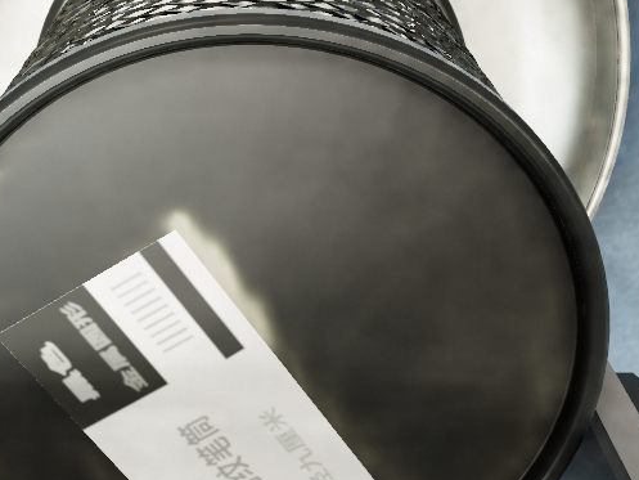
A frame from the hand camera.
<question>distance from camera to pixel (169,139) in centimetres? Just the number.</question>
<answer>10</answer>
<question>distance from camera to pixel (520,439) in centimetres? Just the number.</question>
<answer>12</answer>
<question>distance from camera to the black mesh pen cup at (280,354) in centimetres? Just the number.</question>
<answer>11</answer>
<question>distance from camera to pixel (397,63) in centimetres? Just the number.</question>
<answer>9</answer>
